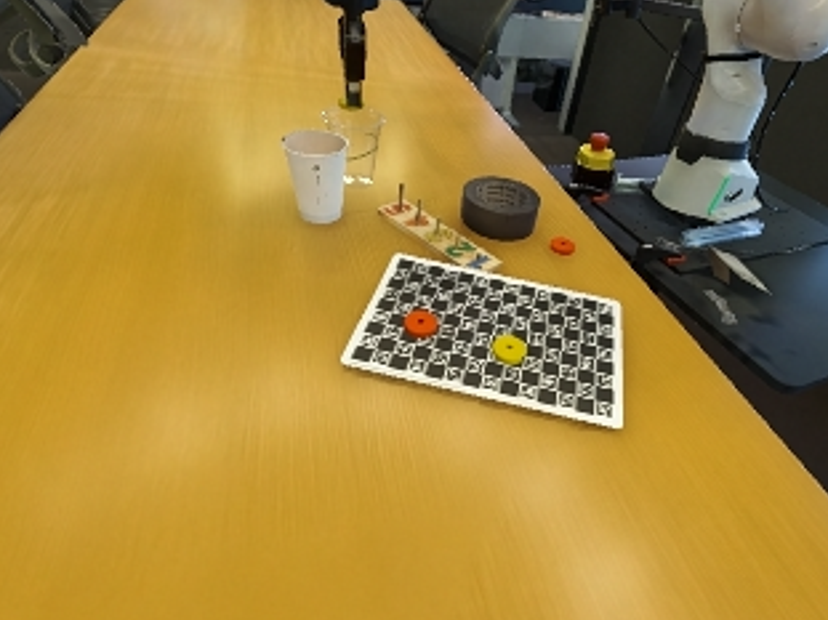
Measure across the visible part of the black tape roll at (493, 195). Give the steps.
True span: about 11.7 cm
Edges: (460, 201), (537, 216)
Apparent span = sqrt((537 - 460)^2 + (216 - 201)^2) = 78 px
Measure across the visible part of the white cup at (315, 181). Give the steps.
True span: about 13.2 cm
Edges: (315, 130), (315, 223)
Apparent span = 223 - 130 = 93 px
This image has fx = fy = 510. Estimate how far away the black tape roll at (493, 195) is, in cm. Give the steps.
Distance from the camera = focal length * true span / apparent span = 510 * 11.7 / 78 = 76.5 cm
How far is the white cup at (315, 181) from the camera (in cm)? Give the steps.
Distance from the camera = focal length * true span / apparent span = 510 * 13.2 / 93 = 72.4 cm
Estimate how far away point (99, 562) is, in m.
0.366
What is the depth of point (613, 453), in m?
0.495
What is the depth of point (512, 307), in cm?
62.0
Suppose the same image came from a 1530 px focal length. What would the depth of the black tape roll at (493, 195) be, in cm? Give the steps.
Distance from the camera = focal length * true span / apparent span = 1530 * 11.7 / 78 = 229.5 cm
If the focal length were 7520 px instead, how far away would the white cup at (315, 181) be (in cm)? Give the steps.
Distance from the camera = focal length * true span / apparent span = 7520 * 13.2 / 93 = 1067.4 cm
